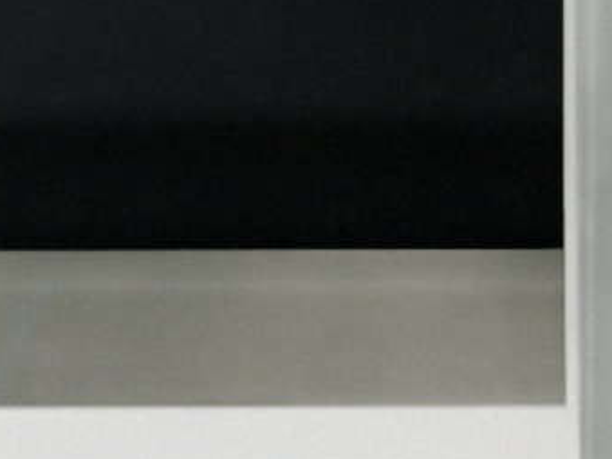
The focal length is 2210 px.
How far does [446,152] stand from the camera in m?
0.216

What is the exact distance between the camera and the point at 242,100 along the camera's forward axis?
216 mm

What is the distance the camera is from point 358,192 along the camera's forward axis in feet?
0.720

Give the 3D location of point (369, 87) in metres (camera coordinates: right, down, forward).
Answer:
(0.006, -0.014, 0.214)

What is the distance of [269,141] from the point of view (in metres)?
0.218

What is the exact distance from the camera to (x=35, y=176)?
0.222 metres

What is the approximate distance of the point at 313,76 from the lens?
0.214 meters

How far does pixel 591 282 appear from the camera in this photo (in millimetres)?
84

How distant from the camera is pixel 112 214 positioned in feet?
0.733

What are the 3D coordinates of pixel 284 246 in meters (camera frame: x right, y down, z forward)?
(-0.002, 0.002, 0.223)

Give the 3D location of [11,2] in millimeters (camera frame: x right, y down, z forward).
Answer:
(-28, -22, 213)

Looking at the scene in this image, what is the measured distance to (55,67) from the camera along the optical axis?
21.6cm

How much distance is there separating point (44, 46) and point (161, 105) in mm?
12
